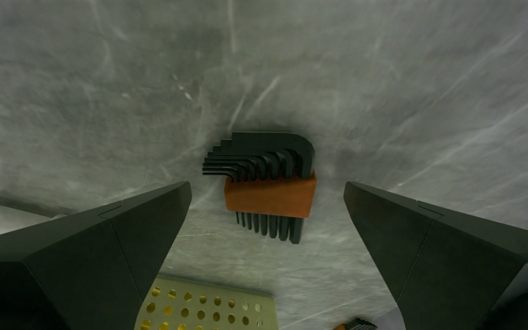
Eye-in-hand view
Is the fingertip distance to point (517, 134) shorter than 7 cm? Answer yes or no.
No
Is the fingertip distance to point (263, 115) shorter than 2 cm? Answer yes or no.
No
Is the fingertip distance to point (203, 142) shorter than 7 cm? Answer yes or no.
Yes
